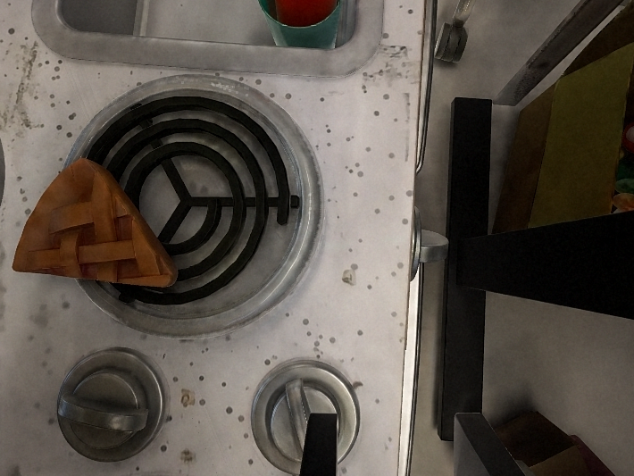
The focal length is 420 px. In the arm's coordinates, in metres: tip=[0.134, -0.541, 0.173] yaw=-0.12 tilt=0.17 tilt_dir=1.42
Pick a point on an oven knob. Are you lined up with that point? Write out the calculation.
Oven knob: at (429, 244)
Going straight down, the gripper lands at: (366, 349)
Gap right in the picture ≈ 0.041 m
Gap up in the picture ≈ 0.053 m
Picture right, in the arm's axes = (cos(yaw), sin(yaw)) = (cos(-0.12), sin(-0.12)) = (0.993, -0.120)
Picture up, in the arm's axes = (-sin(yaw), cos(yaw)) = (0.120, 0.993)
Move = gap right × picture right + gap up × picture up = 0.041 × (0.993, -0.120) + 0.053 × (0.120, 0.993) = (0.047, 0.048) m
Goal = tip + move = (0.134, -0.541) + (0.047, 0.048) = (0.181, -0.493) m
Length of the move = √(0.047² + 0.048²) = 0.067 m
Lined up (within 0.02 m)? 0.067 ≥ 0.02, so no
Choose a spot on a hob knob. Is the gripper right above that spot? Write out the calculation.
Hob knob: at (108, 412)
Going straight down, the gripper lands at: (366, 349)
Gap right in the picture ≈ -0.118 m
Gap up in the picture ≈ -0.023 m
Picture right, in the arm's axes = (cos(yaw), sin(yaw)) = (cos(-0.12), sin(-0.12)) = (0.993, -0.120)
Picture up, in the arm's axes = (-sin(yaw), cos(yaw)) = (0.120, 0.993)
Move = gap right × picture right + gap up × picture up = -0.118 × (0.993, -0.120) + (-0.023) × (0.120, 0.993) = (-0.120, -0.009) m
Goal = tip + move = (0.134, -0.541) + (-0.120, -0.009) = (0.014, -0.550) m
Length of the move = √((-0.120)² + (-0.009)²) = 0.120 m
Lined up (within 0.02 m)? 0.120 ≥ 0.02, so no
